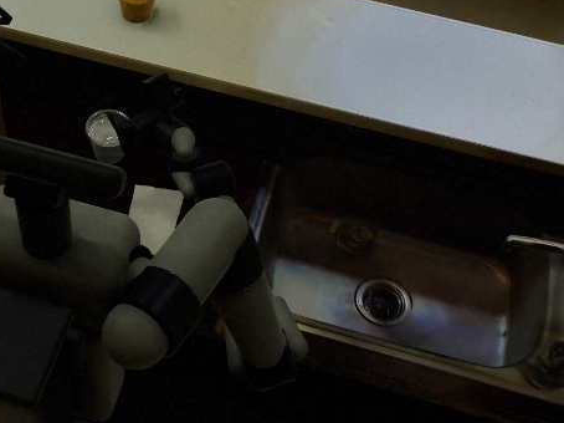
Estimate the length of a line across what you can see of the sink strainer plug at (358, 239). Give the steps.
Physical span ~ 7.8 cm
Endpoints: (335, 233), (372, 244)
Apparent span = sqrt((372 - 335)**2 + (244 - 233)**2) = 39 px
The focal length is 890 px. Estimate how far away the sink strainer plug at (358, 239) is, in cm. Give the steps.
Distance from the camera = focal length * physical span / apparent span = 890 * 7.8 / 39 = 178.0 cm
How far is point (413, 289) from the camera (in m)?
1.794
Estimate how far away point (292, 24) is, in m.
1.633
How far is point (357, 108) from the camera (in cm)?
151.7
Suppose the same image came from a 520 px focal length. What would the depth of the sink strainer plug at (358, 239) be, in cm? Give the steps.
Distance from the camera = focal length * physical span / apparent span = 520 * 7.8 / 39 = 104.0 cm
